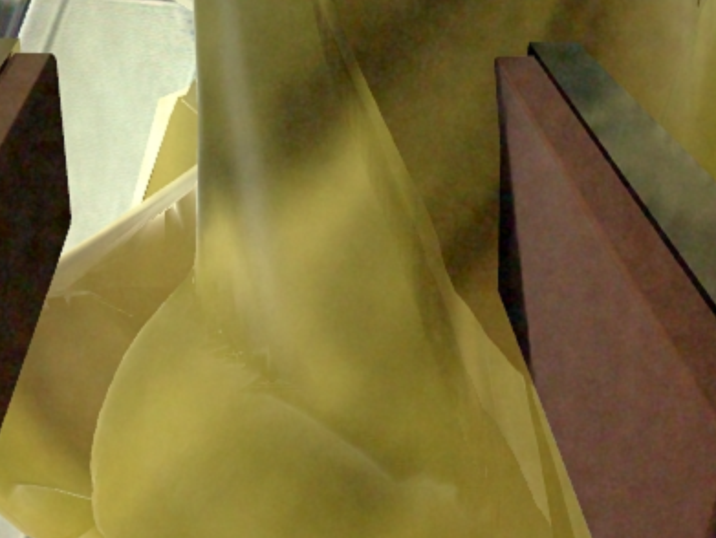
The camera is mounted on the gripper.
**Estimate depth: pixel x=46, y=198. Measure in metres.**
That's 0.074 metres.

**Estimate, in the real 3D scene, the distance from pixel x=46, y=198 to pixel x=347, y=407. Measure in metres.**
I get 0.029 metres.

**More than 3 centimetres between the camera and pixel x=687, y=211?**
Yes.

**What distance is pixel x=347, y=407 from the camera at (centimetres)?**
That's 6.1 centimetres.

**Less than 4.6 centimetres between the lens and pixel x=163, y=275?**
No.

